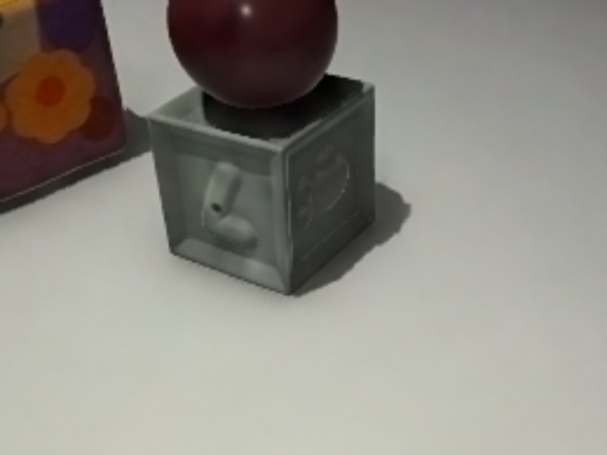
Prompt: For this image, determine the depth of the grey block at column 219, row 181. Answer in centimeters. Tell me briefly.
Response: Roughly 31 centimeters.

Prompt: Can you tell how far the spot at pixel column 291, row 435 is from the camera in centimeters? Tell me briefly.
Response: Around 26 centimeters.

Prompt: I'm checking: the spot at pixel column 526, row 385 further than 12 centimeters from the camera? Answer yes or no.
Response: yes

Prompt: Guess how far the dark red ball at column 282, row 8 is from the lens. Answer in centimeters. Tell me briefly.
Response: About 28 centimeters.

Prompt: The spot at pixel column 319, row 191 — depth in centimeters? Tell me briefly.
Response: 32 centimeters or so.

